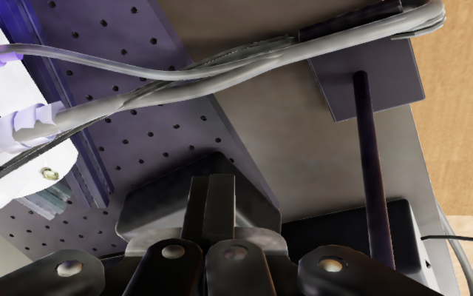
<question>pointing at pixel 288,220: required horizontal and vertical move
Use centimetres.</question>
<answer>5.8 to the right; 17.4 down</answer>
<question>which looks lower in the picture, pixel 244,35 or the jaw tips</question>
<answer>the jaw tips</answer>
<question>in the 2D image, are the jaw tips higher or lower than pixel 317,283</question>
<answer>higher</answer>
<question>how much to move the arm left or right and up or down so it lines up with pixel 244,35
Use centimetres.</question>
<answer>1.2 to the right; 1.8 up</answer>
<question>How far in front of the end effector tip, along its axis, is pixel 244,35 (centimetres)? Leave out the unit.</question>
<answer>23.0</answer>
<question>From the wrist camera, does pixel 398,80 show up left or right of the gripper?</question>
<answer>right</answer>
